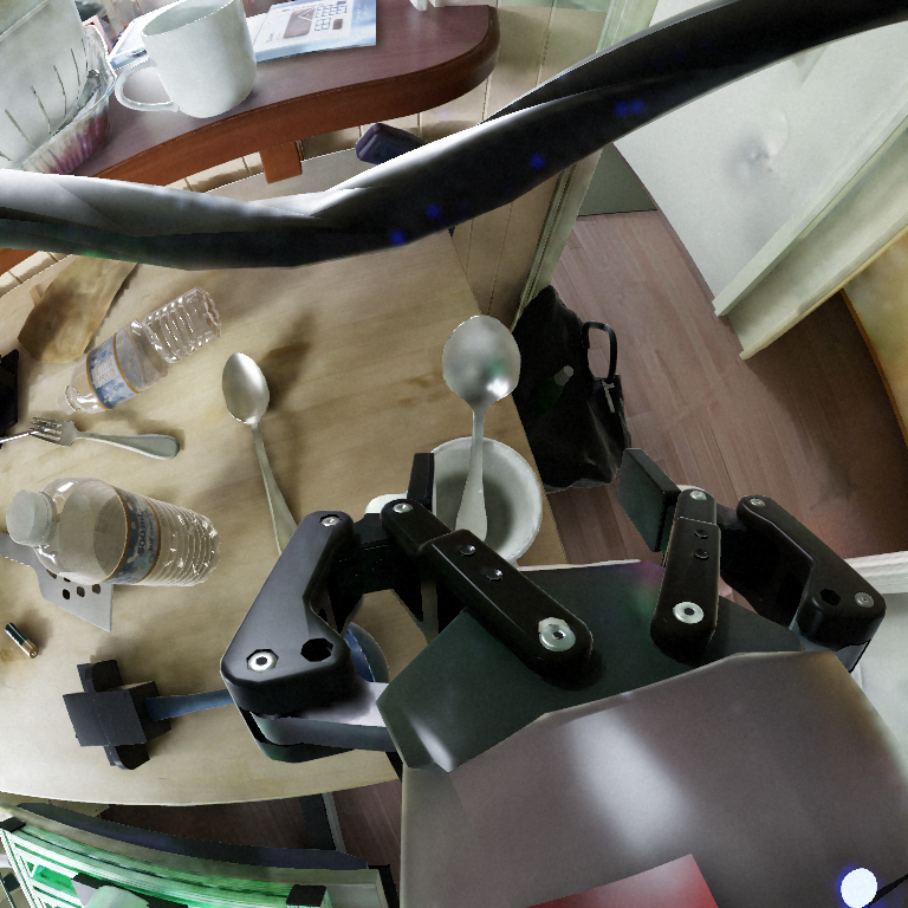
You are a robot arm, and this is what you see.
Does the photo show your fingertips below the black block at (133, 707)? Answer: No.
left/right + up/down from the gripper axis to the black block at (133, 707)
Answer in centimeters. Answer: The gripper should go 28.6 centimeters left and 22.4 centimeters down.
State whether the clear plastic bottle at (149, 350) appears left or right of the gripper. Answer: Left.
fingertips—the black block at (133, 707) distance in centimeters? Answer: 36.4 centimeters, roughly.
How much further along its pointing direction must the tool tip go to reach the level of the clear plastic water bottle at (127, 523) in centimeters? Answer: Roughly 3.7 centimeters ahead of the tips.
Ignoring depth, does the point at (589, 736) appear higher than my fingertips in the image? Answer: No.
